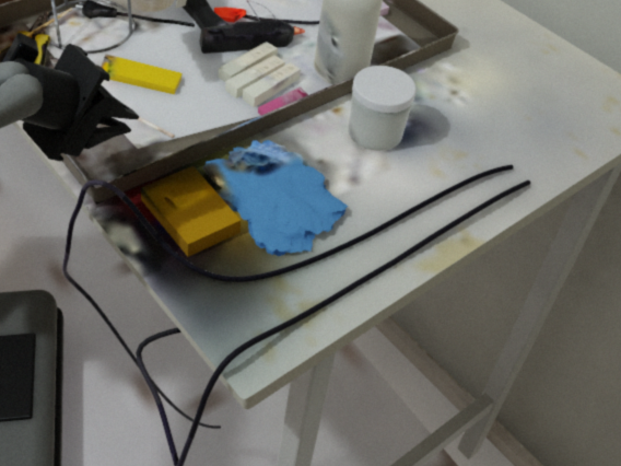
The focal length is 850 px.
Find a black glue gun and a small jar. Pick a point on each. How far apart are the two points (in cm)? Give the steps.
Black glue gun: pixel (236, 38), depth ≈ 121.4 cm
Small jar: pixel (375, 105), depth ≈ 104.2 cm
Offset in the image plane ≈ 19.8 cm
Depth offset = 121.4 - 104.2 = 17.2 cm
Distance = √(offset in the image plane² + depth offset²) = √(19.8² + 17.2²) = 26.2 cm
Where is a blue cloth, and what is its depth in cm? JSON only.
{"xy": [265, 190], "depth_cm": 102.2}
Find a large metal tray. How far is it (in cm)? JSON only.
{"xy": [130, 171], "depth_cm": 105.6}
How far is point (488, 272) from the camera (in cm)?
168.5
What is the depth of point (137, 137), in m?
1.096
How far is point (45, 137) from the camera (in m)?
0.845
